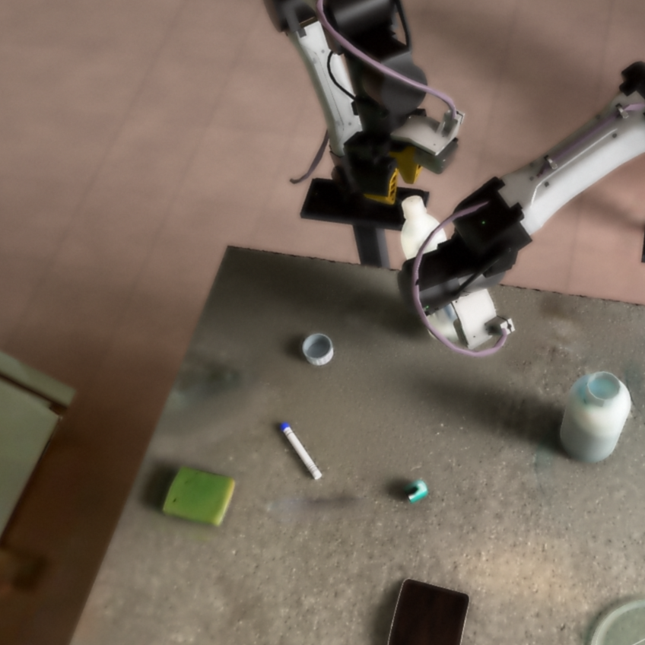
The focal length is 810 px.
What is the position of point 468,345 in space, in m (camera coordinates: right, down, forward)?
(0.199, 0.032, 1.095)

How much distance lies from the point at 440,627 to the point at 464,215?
509mm

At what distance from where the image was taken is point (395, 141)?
100.2 cm

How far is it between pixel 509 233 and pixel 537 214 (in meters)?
0.037

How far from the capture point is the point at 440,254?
95.9 centimetres

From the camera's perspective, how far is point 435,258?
3.137ft

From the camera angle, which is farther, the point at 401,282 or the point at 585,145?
the point at 401,282

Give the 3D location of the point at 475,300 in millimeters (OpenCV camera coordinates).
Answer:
(205, -30, 1075)

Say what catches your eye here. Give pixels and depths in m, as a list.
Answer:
- green sponge (208, 494): 1.136 m

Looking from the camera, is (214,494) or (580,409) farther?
(214,494)

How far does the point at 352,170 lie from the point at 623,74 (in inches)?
13.30

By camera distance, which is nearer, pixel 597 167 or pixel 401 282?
pixel 597 167

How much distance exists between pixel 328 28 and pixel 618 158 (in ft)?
1.141

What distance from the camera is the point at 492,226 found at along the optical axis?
2.962 ft

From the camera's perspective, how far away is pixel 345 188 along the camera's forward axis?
1260 millimetres

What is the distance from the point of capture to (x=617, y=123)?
86.7cm

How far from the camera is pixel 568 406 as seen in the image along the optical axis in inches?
39.99

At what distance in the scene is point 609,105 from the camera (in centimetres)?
88.0
